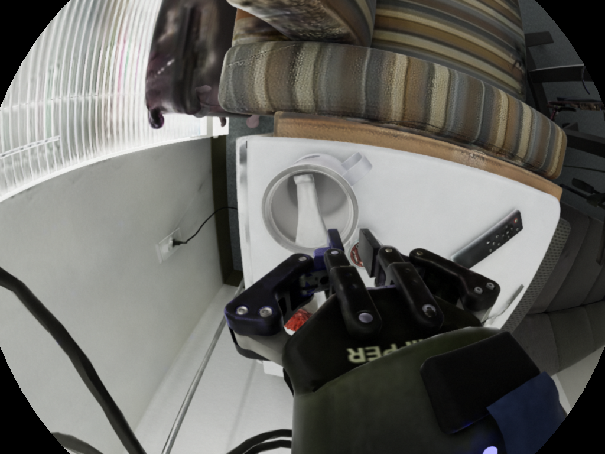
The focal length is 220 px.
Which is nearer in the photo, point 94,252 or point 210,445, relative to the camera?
point 94,252

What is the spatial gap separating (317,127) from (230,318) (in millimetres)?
280

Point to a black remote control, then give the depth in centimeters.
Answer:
[473,248], 28.1 centimeters

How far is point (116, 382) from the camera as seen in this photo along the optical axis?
36.3cm

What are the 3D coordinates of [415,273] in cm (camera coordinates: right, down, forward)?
(5.1, 2.1, 9.2)

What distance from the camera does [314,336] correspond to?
7.1 cm

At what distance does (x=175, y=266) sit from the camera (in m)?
0.702

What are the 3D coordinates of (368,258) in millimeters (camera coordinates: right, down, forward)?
(44, 20, 143)

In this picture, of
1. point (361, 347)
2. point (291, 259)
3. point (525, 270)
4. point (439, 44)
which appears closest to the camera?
point (361, 347)

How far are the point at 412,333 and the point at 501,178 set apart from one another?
0.338 metres

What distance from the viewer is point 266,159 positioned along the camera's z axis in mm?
290

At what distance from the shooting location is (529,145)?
24.7cm

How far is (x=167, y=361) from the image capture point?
62.8 centimetres

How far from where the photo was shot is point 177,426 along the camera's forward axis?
260 millimetres

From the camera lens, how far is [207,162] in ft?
2.735

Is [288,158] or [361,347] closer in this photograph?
[361,347]

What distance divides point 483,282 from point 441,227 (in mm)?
242

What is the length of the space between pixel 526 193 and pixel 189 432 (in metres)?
1.049
